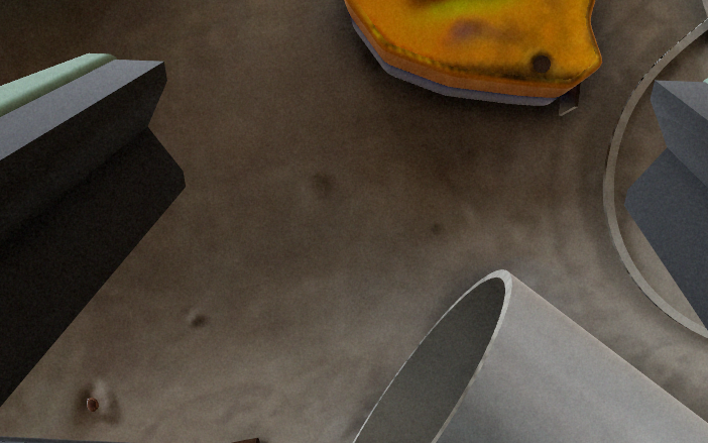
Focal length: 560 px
**Question:** What's the camera's distance to the thin curved strip at pixel 620,130, in mm? Return JSON.
**Answer:** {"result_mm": 164}

**Question:** what's the real distance the thin curved strip at pixel 620,130 to the spot at pixel 215,185
In mm, please. Return JSON.
**Answer:** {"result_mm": 127}

**Question:** Report the depth value at the spot at pixel 247,389. In mm, please. Return JSON.
**Answer:** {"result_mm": 182}

**Question:** What's the as-the-crow-flies distance from the spot at pixel 88,24 to the spot at pixel 307,318, in mm? Return JSON.
**Answer:** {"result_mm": 116}

**Question:** Compute the depth of the spot at pixel 570,25 in camera coordinates. In mm, please. Return JSON.
**Answer:** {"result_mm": 137}

**Question:** If I'm looking through this camera, how far away is the spot at pixel 162,351, in mm? Return JSON.
**Answer:** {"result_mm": 184}

**Question:** Does the spot at pixel 307,318 lie beyond 300 mm of the camera? Return JSON.
**Answer:** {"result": false}

**Question:** From this vantage point, how far off is the spot at pixel 88,24, in mm? Return JSON.
**Answer:** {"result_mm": 183}

